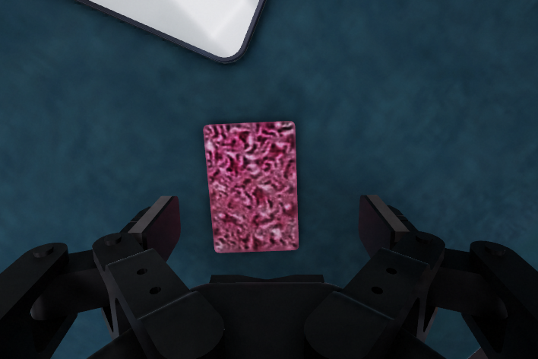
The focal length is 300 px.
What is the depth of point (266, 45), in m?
0.18
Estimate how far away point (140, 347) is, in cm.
6.1
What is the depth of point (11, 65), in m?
0.18
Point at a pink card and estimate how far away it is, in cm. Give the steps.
Position in the image: (257, 169)
Edges: (248, 122), (254, 251)
Apparent size = sqrt((254 - 248)**2 + (251 - 122)**2) = 129 px
Physical size ~ 8.7 cm
Depth = focal length * physical size / apparent size = 300 * 8.7 / 129 = 20.2 cm
